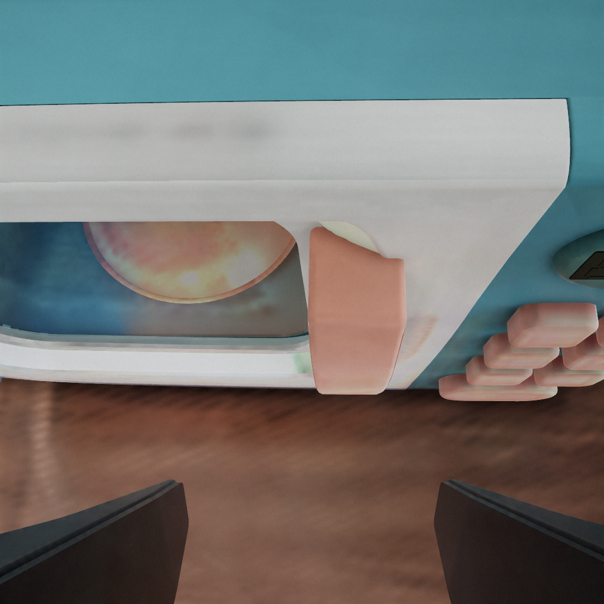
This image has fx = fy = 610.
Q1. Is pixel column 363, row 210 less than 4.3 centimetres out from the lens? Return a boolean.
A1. false

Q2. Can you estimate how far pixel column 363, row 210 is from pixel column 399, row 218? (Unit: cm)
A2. about 0.6 centimetres

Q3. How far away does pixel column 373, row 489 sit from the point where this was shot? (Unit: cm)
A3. about 21.5 centimetres

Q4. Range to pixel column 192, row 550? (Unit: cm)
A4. about 20.9 centimetres

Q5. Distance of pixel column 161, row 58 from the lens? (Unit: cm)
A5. about 9.1 centimetres

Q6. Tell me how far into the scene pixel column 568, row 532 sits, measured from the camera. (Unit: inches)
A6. about 2.4 inches

